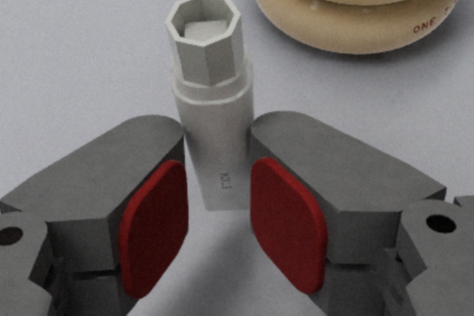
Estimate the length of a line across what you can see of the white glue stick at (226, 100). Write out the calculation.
Real span: about 2.0 cm
Opposite edges: (177, 105), (253, 98)
Apparent span = sqrt((253 - 177)^2 + (105 - 98)^2) = 76 px
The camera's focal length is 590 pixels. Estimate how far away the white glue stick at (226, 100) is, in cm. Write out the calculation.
Distance = focal length * real span / apparent span = 590 * 2.0 / 76 = 15.5 cm
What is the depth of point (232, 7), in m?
0.141
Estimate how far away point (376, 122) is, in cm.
25.9
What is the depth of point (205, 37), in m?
0.146
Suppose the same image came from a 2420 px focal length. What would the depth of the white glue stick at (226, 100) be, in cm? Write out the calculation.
Distance = focal length * real span / apparent span = 2420 * 2.0 / 76 = 63.7 cm
